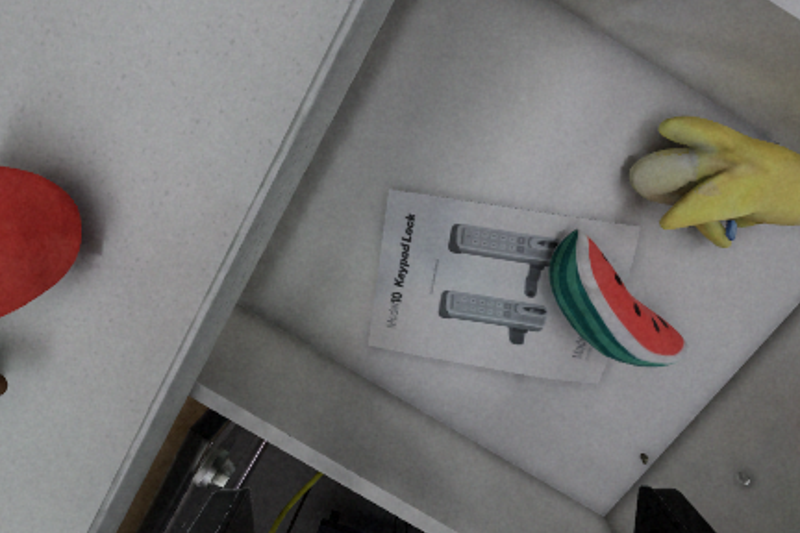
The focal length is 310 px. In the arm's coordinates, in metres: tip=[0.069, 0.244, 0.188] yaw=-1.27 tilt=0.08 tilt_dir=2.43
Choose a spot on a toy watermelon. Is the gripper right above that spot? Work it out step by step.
Toy watermelon: at (597, 317)
Spot straight below the gripper: (435, 250)
Offset right in the image ≈ 0.120 m
Offset up in the image ≈ -0.035 m
Image right, in the arm's axes = (cos(yaw), sin(yaw)) = (cos(-1.27), sin(-1.27)) = (0.296, -0.955)
Image up, in the arm's axes = (-sin(yaw), cos(yaw)) = (0.955, 0.296)
Move = offset right · image right + offset up · image up = 0.120 · (0.296, -0.955) + (-0.035) · (0.955, 0.296) = (0.002, -0.125) m
Target = tip + move = (0.069, 0.244) + (0.002, -0.125) = (0.071, 0.119) m
Length of the move = √(0.002² + (-0.125)²) = 0.125 m
Lined up (within 0.02 m)? 0.125 ≥ 0.02, so no
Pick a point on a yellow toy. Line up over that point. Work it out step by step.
Yellow toy: at (750, 174)
Spot straight below the gripper: (435, 250)
Offset right in the image ≈ 0.202 m
Offset up in the image ≈ 0.069 m
Image right, in the arm's axes = (cos(yaw), sin(yaw)) = (cos(-1.27), sin(-1.27)) = (0.296, -0.955)
Image up, in the arm's axes = (-sin(yaw), cos(yaw)) = (0.955, 0.296)
Move = offset right · image right + offset up · image up = 0.202 · (0.296, -0.955) + 0.069 · (0.955, 0.296) = (0.126, -0.172) m
Target = tip + move = (0.069, 0.244) + (0.126, -0.172) = (0.195, 0.072) m
Length of the move = √(0.126² + (-0.172)²) = 0.213 m
Lined up before moving (within 0.02 m)? 0.213 ≥ 0.02, so no
